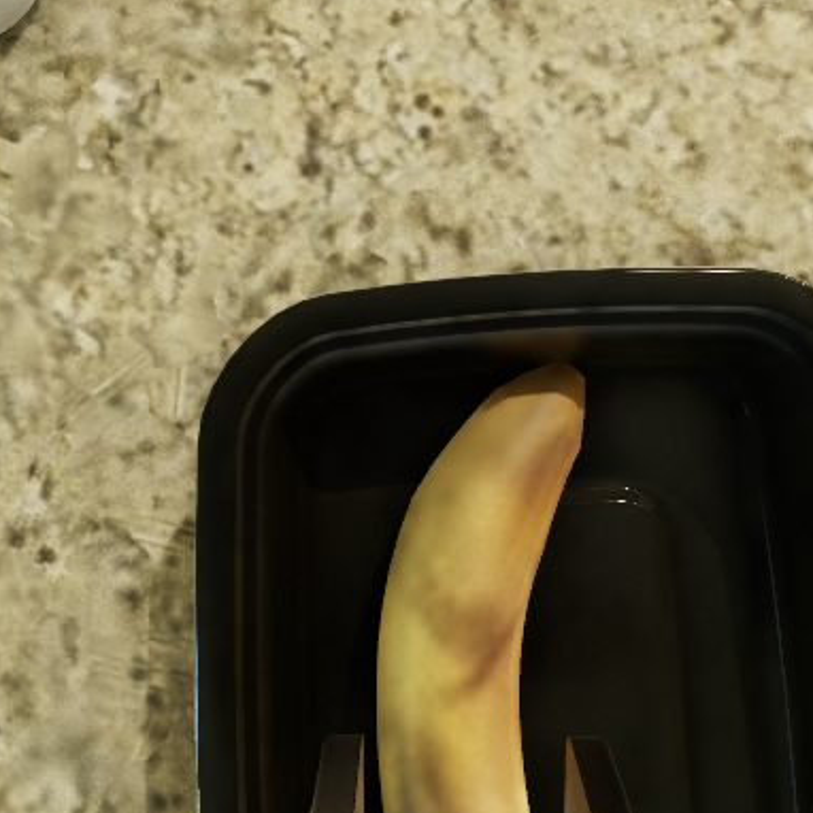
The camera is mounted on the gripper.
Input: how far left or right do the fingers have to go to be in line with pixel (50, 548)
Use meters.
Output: Roughly 0.100 m to the left.
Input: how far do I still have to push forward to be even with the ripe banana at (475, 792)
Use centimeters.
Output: 2.9 cm along the approach axis.
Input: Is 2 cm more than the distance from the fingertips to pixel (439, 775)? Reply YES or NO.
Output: NO.
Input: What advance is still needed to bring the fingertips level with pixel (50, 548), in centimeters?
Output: About 6.8 cm.
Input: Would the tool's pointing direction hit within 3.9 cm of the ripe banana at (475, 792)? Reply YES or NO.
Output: YES.
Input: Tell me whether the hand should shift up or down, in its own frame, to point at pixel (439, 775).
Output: You'd move down.
